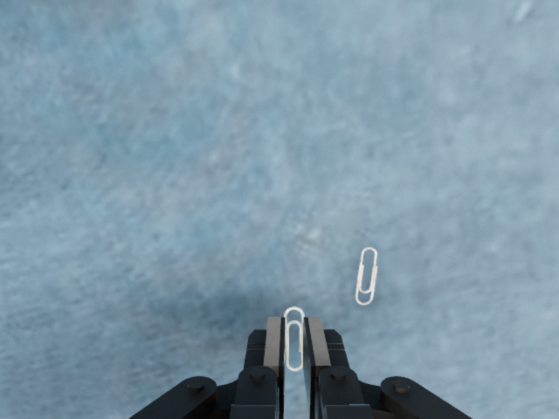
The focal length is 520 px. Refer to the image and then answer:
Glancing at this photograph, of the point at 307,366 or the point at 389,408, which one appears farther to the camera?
the point at 307,366

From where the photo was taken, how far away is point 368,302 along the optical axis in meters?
0.24

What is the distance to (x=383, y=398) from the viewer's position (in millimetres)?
155

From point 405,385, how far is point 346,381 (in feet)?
0.06

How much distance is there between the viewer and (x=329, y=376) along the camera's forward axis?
16.3cm

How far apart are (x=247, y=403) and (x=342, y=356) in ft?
0.15

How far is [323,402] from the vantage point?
0.15 meters

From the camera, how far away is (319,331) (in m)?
0.19

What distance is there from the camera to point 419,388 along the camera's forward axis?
0.16m

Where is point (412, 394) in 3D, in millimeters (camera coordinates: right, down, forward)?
(39, 55, 154)

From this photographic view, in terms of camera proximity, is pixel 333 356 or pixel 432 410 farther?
pixel 333 356

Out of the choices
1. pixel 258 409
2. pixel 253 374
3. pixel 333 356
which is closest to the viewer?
pixel 258 409

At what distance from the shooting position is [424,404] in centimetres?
15.0

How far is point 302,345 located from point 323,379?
0.156 ft

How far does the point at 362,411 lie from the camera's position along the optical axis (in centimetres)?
13.9

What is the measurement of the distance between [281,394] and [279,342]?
0.059 ft

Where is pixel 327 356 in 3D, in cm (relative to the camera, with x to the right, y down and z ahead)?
(1.6, 4.9, 17.6)
